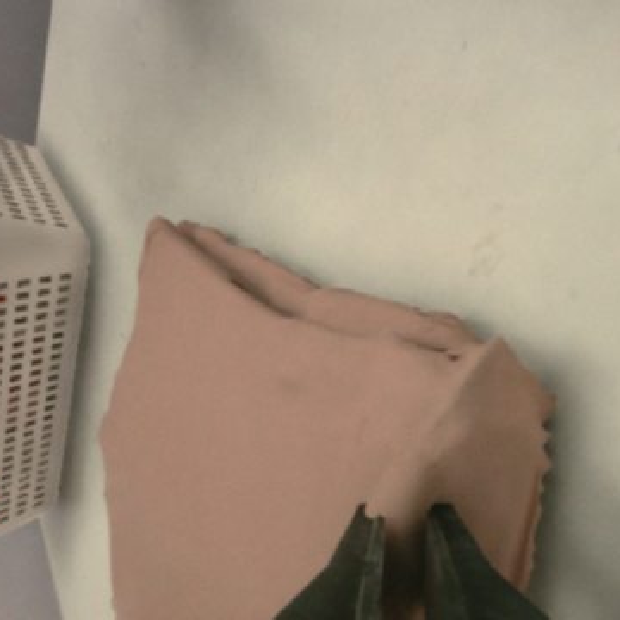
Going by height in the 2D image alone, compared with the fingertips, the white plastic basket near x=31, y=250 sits higher.
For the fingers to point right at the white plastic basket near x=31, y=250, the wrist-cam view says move up.
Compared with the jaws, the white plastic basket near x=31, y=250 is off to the left.
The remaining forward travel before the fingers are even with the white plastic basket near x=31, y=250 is 28.6 cm.
